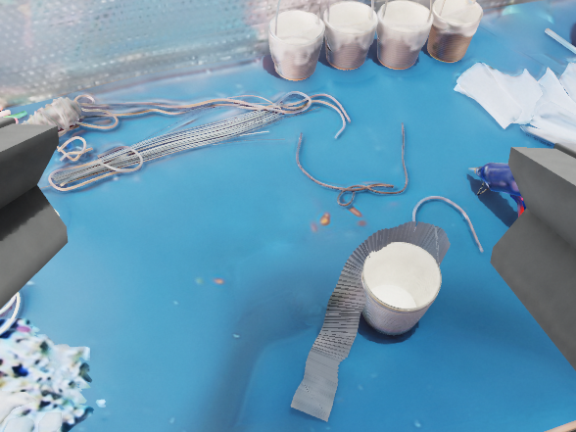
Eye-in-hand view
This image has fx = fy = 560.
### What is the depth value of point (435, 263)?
About 0.53 m

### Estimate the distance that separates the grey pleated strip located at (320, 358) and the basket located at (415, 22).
About 0.51 m

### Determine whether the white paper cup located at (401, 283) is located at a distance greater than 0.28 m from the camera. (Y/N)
Y

